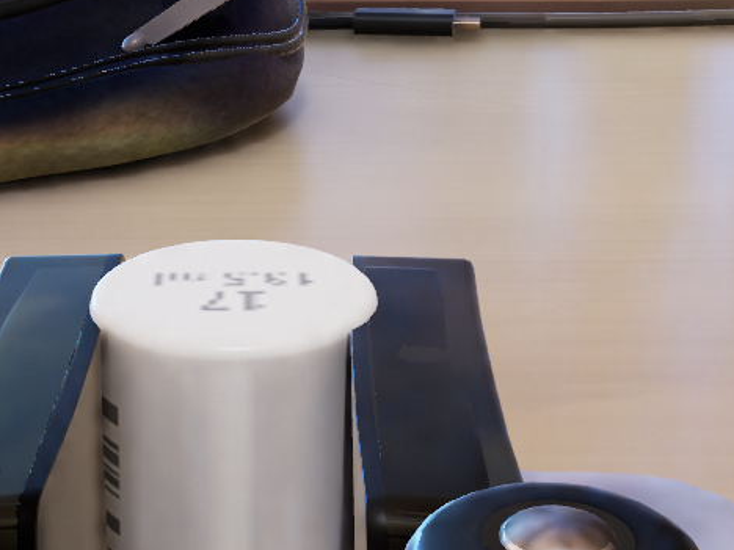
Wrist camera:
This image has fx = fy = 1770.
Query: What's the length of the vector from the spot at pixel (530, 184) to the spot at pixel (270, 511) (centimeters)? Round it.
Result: The spot at pixel (270, 511) lies at a distance from the spot at pixel (530, 184) of about 27 cm.
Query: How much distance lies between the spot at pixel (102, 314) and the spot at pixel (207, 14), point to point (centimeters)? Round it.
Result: The real-world distance between the spot at pixel (102, 314) and the spot at pixel (207, 14) is approximately 29 cm.
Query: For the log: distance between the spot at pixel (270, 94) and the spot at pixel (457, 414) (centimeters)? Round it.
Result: The actual distance between the spot at pixel (270, 94) and the spot at pixel (457, 414) is close to 31 cm.
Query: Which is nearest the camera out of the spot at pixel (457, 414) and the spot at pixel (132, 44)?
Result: When the spot at pixel (457, 414) and the spot at pixel (132, 44) are compared by distance to the camera, the closer is the spot at pixel (457, 414).
